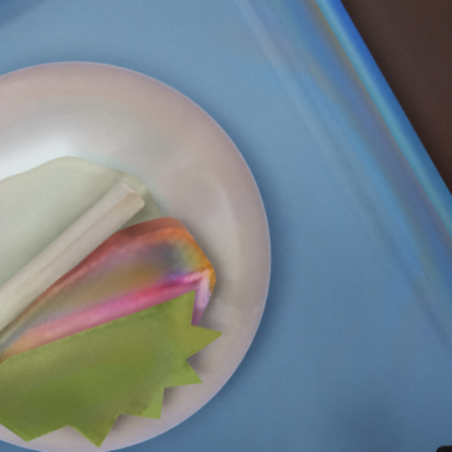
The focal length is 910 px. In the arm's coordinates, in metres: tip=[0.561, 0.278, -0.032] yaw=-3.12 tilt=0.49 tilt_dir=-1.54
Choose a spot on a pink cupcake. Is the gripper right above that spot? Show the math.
Pink cupcake: at (88, 231)
Going straight down, the gripper lands at: (77, 418)
Gap right in the image ≈ 0.003 m
Gap up in the image ≈ 0.030 m
Image right, in the arm's axes = (cos(yaw), sin(yaw)) = (cos(-3.12), sin(-3.12)) = (-1.000, -0.022)
Image up, in the arm's axes = (-sin(yaw), cos(yaw)) = (0.022, -1.000)
Move = gap right × image right + gap up × image up = 0.003 × (-1.000, -0.022) + 0.030 × (0.022, -1.000) = (-0.002, -0.030) m
Goal = tip + move = (0.561, 0.278) + (-0.002, -0.030) = (0.559, 0.248) m
Length of the move = √((-0.002)² + (-0.030)²) = 0.030 m
Lined up (within 0.02 m)? 0.030 ≥ 0.02, so no
